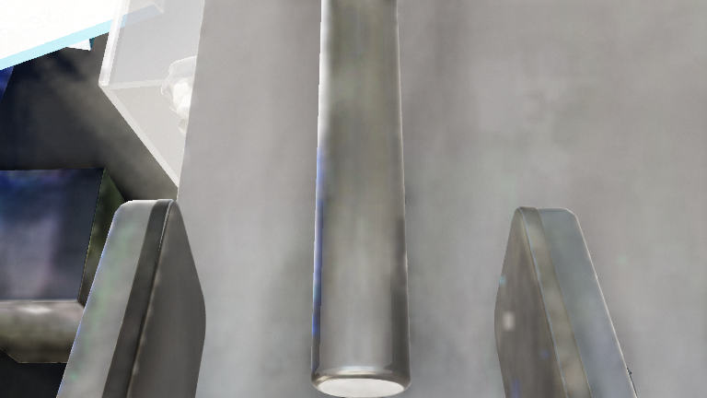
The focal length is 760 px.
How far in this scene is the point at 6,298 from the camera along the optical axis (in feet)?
1.550

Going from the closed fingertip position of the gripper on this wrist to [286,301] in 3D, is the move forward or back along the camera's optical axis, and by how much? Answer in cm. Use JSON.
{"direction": "forward", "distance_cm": 3.5}

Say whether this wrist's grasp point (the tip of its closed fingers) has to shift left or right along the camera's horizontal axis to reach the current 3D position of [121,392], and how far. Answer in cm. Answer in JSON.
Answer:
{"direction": "left", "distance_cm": 1.9}

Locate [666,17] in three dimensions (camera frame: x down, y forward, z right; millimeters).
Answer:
(-35, 145, 60)

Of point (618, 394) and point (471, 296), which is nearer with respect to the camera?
point (618, 394)

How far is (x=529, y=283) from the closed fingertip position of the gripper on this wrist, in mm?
23

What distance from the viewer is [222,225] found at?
135 mm

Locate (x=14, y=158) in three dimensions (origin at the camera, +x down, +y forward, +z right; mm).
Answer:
(-27, 511, -229)

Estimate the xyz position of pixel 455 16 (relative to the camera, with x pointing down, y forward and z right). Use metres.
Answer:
(-0.037, 0.152, 0.020)

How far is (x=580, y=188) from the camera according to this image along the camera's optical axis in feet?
0.424

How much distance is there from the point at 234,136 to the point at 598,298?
88 mm

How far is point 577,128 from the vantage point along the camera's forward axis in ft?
0.444

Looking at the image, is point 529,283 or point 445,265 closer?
point 529,283

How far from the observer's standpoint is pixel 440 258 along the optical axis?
0.126 meters

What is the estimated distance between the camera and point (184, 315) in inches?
3.41

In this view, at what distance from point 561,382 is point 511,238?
24mm

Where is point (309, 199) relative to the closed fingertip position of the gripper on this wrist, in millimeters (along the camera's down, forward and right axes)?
(-6, 44, -7)

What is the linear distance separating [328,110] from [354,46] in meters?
0.010

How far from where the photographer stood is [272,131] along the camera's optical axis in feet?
0.472

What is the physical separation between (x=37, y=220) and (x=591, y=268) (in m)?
0.484

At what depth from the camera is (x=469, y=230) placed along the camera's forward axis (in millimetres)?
128

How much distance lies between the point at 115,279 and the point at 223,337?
5.2cm

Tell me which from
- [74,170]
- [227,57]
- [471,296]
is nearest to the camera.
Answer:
[471,296]

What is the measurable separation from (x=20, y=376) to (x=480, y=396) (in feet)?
1.873

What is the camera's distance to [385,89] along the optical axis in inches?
4.07

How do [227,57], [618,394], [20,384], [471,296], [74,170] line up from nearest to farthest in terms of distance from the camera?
[618,394]
[471,296]
[227,57]
[74,170]
[20,384]

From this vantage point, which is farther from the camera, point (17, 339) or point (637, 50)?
point (17, 339)
